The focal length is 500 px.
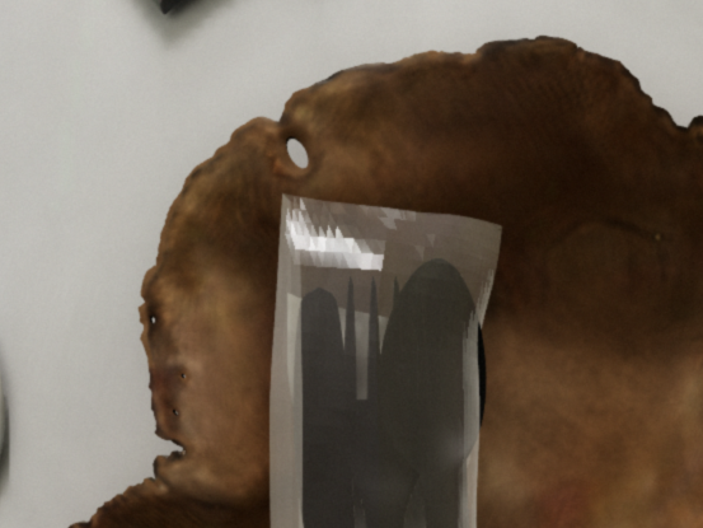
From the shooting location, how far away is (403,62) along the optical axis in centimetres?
14.3

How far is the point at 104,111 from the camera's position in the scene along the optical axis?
221 mm

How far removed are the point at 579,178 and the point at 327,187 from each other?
0.258ft

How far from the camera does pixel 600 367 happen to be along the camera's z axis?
153 millimetres

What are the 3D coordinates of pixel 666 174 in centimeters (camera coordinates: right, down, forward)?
(9.9, -2.9, 13.5)

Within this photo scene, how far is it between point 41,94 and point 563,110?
0.857ft

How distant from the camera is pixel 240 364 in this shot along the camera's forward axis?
0.476 feet

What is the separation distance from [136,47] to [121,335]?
0.470 ft

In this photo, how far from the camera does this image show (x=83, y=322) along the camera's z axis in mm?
202

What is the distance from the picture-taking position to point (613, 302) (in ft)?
0.49

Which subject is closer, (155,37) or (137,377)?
(137,377)

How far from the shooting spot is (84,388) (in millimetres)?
196

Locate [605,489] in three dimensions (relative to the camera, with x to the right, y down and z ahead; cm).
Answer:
(8.7, 7.8, 14.5)

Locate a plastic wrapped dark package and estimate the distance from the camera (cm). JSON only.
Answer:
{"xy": [390, 369], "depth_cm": 10.2}

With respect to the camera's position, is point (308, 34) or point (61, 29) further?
point (61, 29)

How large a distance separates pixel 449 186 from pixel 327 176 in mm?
37

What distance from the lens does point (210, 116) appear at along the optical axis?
20.7 cm
